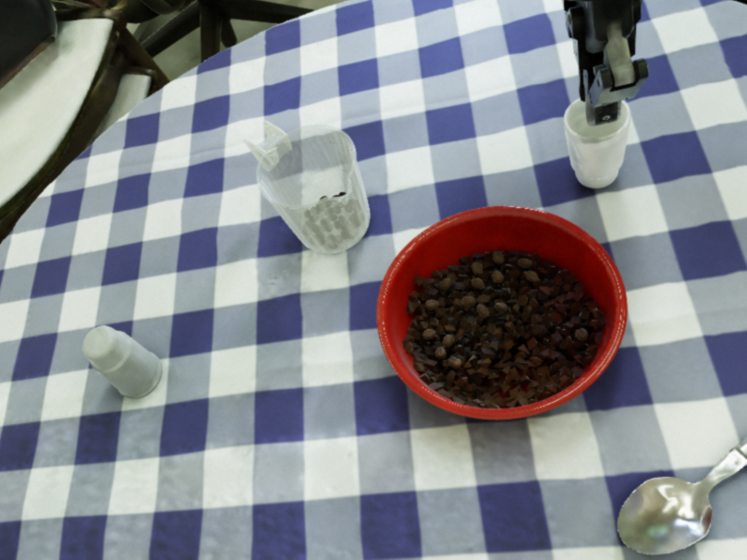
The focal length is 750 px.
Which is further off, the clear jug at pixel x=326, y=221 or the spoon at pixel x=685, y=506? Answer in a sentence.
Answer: Comparing how far the clear jug at pixel x=326, y=221 and the spoon at pixel x=685, y=506 are from the camera, the farther is the clear jug.
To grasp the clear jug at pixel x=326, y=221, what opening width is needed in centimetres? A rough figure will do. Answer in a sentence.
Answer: The estimated width of the clear jug at pixel x=326, y=221 is 8 centimeters.
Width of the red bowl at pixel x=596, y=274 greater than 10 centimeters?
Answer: Yes.
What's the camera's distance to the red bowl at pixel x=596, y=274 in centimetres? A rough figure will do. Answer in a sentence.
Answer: The z-distance from the camera to the red bowl at pixel x=596, y=274 is 51 centimeters.
